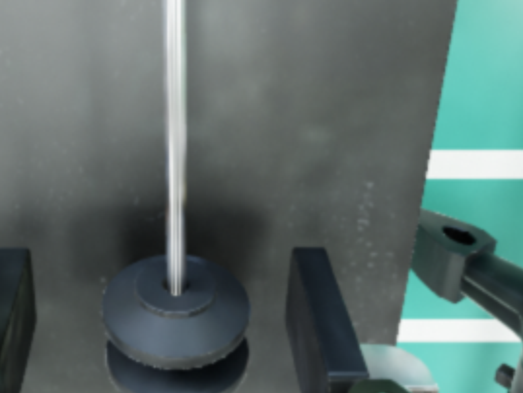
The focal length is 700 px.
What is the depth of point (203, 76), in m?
0.147
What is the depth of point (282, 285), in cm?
17.1
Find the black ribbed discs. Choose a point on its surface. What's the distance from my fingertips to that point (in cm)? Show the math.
Where the fingertips would meet: at (161, 273), depth ≈ 15.9 cm
Black ribbed discs: at (210, 316), depth ≈ 14.1 cm
Forward = object depth − fingertip depth = 14.1 − 15.9 = -1.8 cm
Right of the fingertips ≈ 1.0 cm
Down from the fingertips ≈ 0.4 cm
Distance = √(forward² + right² + down²) = √((-1.8)² + 1.0² + 0.4²) = 2.1 cm
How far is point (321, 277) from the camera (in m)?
0.140
